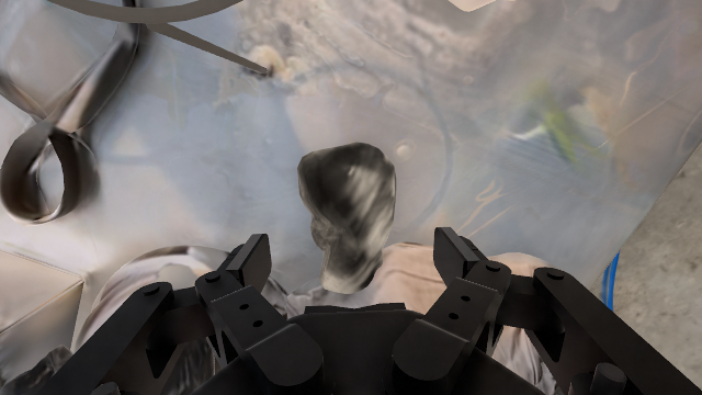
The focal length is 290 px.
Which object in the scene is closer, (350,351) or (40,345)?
(350,351)

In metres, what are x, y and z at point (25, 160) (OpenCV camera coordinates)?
(-0.251, -0.028, 0.221)

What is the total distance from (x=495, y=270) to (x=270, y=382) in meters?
0.081

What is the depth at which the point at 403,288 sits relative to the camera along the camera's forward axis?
225 mm

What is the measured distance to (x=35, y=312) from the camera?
224 millimetres

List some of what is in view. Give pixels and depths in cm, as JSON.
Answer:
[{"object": "wire ring stand", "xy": [155, 19], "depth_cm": 9.8}, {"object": "coiled belts", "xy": [19, 194], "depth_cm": 23.0}]

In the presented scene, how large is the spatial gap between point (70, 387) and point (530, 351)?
282 mm

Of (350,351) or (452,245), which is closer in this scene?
(350,351)

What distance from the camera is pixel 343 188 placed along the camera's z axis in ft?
0.735

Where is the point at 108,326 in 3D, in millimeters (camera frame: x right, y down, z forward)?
(-69, 36, 81)

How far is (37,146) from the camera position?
0.716ft

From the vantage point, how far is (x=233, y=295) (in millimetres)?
85

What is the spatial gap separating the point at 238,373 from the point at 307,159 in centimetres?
18.1

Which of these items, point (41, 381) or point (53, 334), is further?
point (53, 334)

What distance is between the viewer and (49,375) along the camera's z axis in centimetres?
20.9

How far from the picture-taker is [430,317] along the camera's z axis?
0.239 feet

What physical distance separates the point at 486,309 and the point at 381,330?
28 millimetres

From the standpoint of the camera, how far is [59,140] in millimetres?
212
